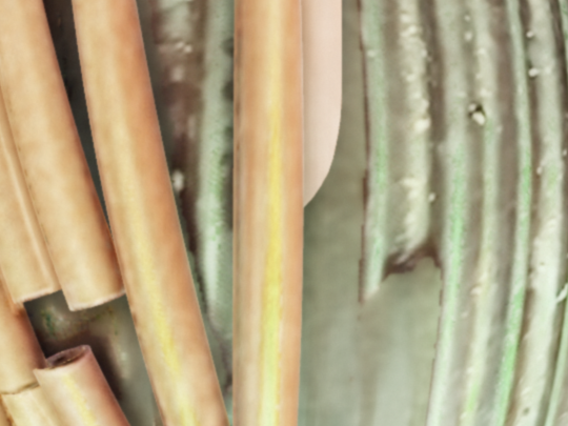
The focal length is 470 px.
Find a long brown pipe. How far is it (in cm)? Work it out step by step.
Pixel: (254, 293)
Opposite edges: (233, 208), (303, 208)
Size in pixels = 303 - 233 = 70 px
True size ~ 1.9 cm
Depth = focal length * true size / size in pixels = 470 * 1.9 / 70 = 12.8 cm
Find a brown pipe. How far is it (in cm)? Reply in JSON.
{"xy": [7, 181], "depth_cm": 12.4}
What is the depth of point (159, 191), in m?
0.12
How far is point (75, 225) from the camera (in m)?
0.12
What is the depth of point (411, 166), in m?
0.14
